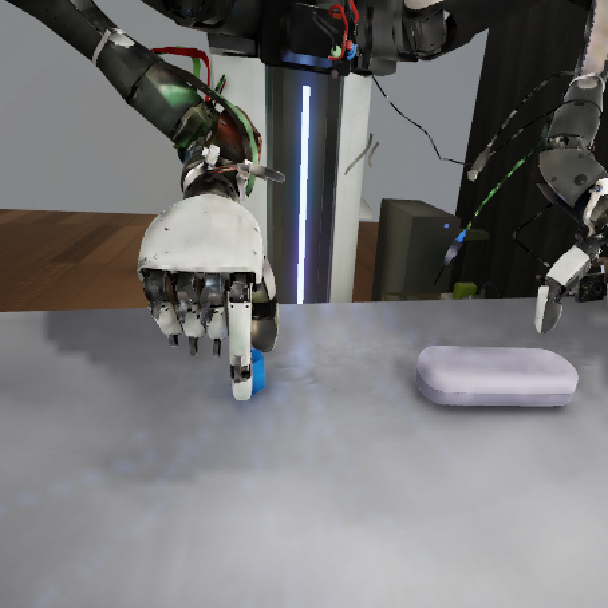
Question: Looking at this photo, what's the depth of the grey purple case?
Answer: The grey purple case appears at a camera distance of 394 mm.

Question: Give me the longest visible dimension of the grey purple case.
Answer: Judging from the image, the grey purple case is about 158 mm long.

